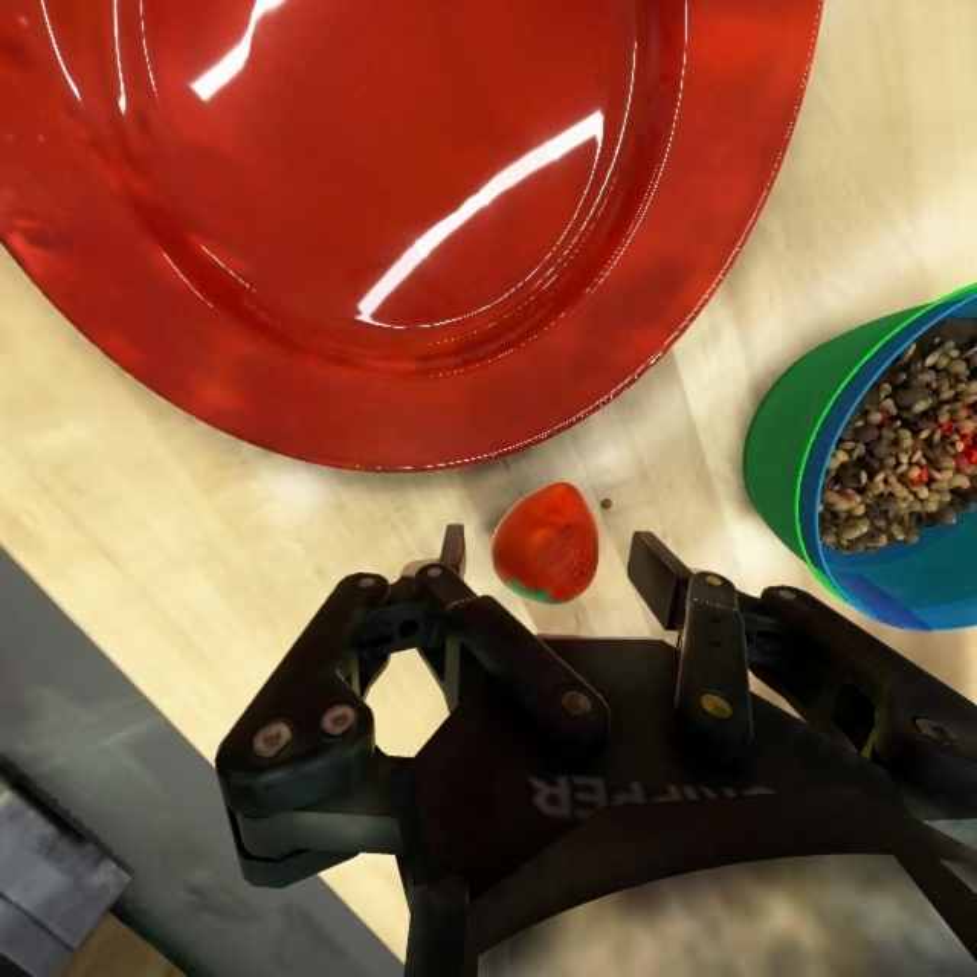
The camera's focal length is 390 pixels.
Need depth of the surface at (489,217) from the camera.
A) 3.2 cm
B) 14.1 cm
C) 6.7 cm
B

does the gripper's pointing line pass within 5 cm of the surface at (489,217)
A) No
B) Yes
A

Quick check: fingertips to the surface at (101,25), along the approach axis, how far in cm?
0.9 cm

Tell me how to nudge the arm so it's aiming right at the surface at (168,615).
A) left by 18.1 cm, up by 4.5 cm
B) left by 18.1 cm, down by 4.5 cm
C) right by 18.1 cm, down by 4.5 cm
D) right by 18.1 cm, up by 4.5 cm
B

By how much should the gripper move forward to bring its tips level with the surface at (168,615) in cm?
1.2 cm

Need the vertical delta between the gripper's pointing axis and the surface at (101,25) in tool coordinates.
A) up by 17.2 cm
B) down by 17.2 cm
A

